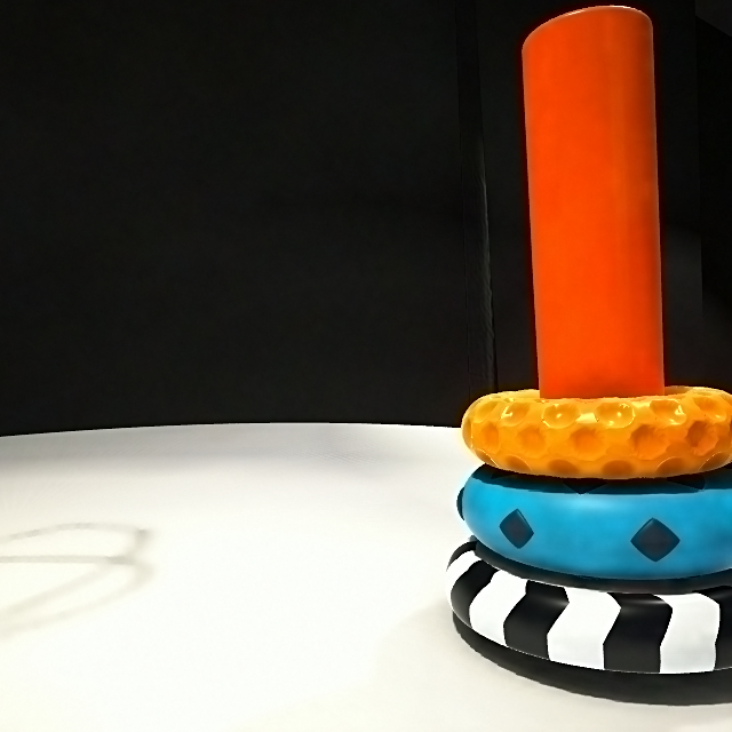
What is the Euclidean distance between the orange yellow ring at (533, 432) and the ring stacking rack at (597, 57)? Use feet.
0.4 feet
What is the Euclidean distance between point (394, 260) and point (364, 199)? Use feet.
0.6 feet
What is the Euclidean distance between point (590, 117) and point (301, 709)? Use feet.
0.6 feet
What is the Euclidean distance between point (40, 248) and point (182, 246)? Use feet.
0.9 feet
